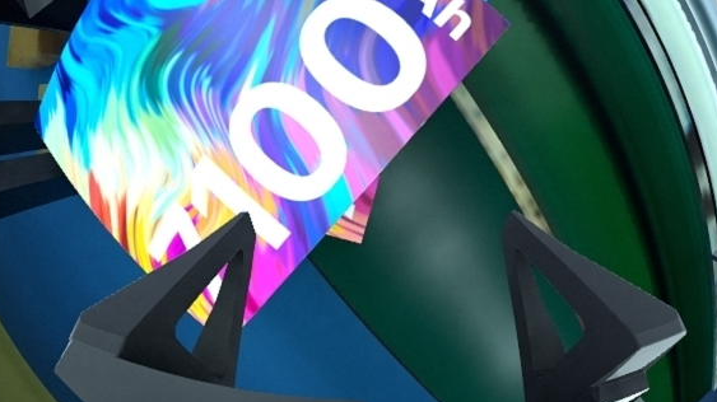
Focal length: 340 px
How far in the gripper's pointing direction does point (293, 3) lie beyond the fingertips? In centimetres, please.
10.7
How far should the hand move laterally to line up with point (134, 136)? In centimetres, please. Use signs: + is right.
-16.4
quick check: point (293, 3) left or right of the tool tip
left
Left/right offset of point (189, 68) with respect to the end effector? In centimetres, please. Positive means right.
-11.6
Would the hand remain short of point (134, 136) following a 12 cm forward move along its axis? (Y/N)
N.
